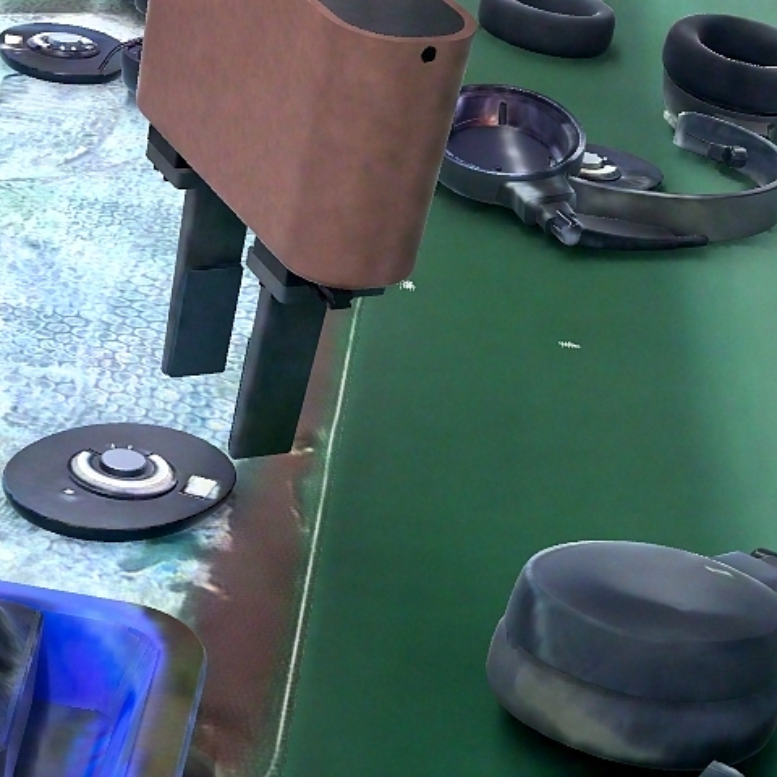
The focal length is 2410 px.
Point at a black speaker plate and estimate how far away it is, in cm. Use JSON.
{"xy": [127, 494], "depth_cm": 89.1}
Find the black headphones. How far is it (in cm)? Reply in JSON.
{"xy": [701, 653], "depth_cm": 74.3}
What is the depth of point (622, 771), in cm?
77.8
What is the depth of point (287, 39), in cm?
71.2
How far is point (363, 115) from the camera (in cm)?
69.4
